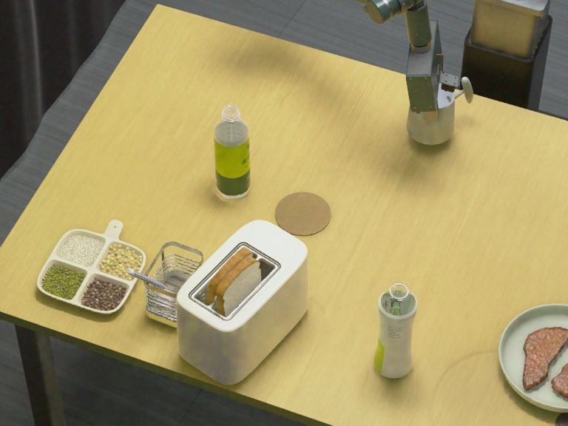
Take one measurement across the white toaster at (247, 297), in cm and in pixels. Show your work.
Actual span ≈ 27.6 cm
Edge pixels: (185, 360), (302, 242)
Span in the image = √((302 − 185)² + (360 − 242)²) = 166 px
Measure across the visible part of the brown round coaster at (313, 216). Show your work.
Actual span ≈ 10.1 cm
Edge pixels: (275, 214), (331, 214)
Span in the image = 331 − 275 = 56 px
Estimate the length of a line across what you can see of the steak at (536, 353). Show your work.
Actual span ≈ 5.5 cm
Edge pixels: (523, 346), (551, 362)
Span in the image = √((551 − 523)² + (362 − 346)²) = 32 px
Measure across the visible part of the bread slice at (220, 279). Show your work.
Actual span ≈ 10.6 cm
Edge pixels: (205, 298), (248, 248)
Span in the image = √((248 − 205)² + (298 − 248)²) = 66 px
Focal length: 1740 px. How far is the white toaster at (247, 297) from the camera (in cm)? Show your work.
Distance = focal length × actual span / span in the image = 1740 × 27.6 / 166 = 289.3 cm
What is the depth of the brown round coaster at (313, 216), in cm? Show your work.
Distance = focal length × actual span / span in the image = 1740 × 10.1 / 56 = 313.8 cm
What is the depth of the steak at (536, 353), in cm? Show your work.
Distance = focal length × actual span / span in the image = 1740 × 5.5 / 32 = 299.1 cm
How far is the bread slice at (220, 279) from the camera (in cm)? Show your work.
Distance = focal length × actual span / span in the image = 1740 × 10.6 / 66 = 279.5 cm
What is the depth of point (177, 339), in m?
2.889
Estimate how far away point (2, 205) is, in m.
4.114
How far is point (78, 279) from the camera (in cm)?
301.4
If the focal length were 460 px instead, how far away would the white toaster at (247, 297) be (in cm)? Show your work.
Distance = focal length × actual span / span in the image = 460 × 27.6 / 166 = 76.5 cm
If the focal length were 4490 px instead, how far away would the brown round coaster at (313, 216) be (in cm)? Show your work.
Distance = focal length × actual span / span in the image = 4490 × 10.1 / 56 = 809.8 cm
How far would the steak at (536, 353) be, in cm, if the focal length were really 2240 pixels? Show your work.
Distance = focal length × actual span / span in the image = 2240 × 5.5 / 32 = 385.0 cm
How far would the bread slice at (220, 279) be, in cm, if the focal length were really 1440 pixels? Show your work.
Distance = focal length × actual span / span in the image = 1440 × 10.6 / 66 = 231.3 cm
